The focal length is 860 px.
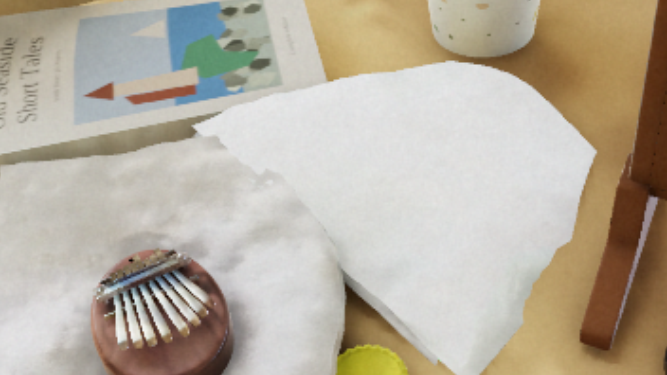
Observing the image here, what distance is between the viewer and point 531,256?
38.5cm

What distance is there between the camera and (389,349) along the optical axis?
1.184ft

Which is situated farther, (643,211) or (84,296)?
(84,296)

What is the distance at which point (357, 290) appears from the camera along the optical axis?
375 mm

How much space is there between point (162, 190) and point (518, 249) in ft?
0.546

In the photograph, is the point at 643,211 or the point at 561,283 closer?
the point at 643,211

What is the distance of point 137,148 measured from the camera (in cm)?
45.3

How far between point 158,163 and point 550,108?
19.7 centimetres

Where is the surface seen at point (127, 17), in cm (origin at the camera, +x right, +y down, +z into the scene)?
(-11.9, -9.8, 48.9)

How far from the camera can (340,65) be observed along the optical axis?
50.6cm

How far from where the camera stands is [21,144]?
44.2 cm

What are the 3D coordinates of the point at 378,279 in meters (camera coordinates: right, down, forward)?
(0.019, 0.039, 0.375)

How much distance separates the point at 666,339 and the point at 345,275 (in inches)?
5.15

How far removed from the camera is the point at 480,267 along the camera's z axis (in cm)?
37.8

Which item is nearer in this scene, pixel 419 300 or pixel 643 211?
pixel 643 211

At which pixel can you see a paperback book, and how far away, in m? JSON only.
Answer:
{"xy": [154, 59], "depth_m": 0.475}

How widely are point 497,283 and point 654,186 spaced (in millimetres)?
77

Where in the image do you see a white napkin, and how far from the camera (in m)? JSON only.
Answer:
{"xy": [444, 186], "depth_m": 0.402}

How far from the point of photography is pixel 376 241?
38.6 centimetres
